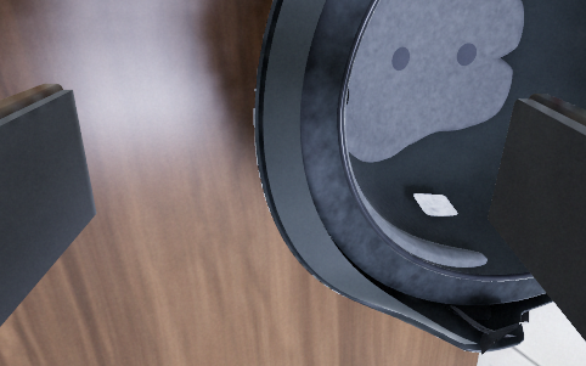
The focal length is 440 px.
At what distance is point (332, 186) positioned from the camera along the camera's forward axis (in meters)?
0.166

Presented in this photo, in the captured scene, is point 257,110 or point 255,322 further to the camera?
point 255,322

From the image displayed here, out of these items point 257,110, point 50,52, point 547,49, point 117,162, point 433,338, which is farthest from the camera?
point 433,338

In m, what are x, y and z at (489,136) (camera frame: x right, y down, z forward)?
(0.124, -0.029, 0.279)

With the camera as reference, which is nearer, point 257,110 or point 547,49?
point 257,110

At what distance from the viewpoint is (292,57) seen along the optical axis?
0.136 m

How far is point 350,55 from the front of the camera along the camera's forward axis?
0.147 m

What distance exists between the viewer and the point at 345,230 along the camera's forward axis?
6.89 inches

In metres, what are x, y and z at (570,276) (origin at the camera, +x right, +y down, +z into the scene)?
(0.044, 0.015, 0.070)

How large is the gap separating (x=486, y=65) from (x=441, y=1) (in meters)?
0.053

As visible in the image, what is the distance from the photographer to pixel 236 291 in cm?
30.6

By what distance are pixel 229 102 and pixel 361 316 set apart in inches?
8.32

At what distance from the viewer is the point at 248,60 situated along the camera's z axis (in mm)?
246

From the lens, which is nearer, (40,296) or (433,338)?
(40,296)

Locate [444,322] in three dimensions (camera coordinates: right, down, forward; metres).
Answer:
(0.068, 0.063, 0.197)

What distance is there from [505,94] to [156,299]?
0.257 metres

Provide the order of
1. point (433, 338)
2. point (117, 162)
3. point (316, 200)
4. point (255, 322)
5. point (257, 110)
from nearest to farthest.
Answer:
1. point (257, 110)
2. point (316, 200)
3. point (117, 162)
4. point (255, 322)
5. point (433, 338)

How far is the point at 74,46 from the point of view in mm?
214

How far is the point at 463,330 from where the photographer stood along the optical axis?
0.197 meters

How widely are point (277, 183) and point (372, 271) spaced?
66 mm

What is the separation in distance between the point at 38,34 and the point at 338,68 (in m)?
0.149

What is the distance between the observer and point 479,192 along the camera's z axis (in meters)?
0.263

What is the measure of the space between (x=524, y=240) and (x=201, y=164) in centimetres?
20.3
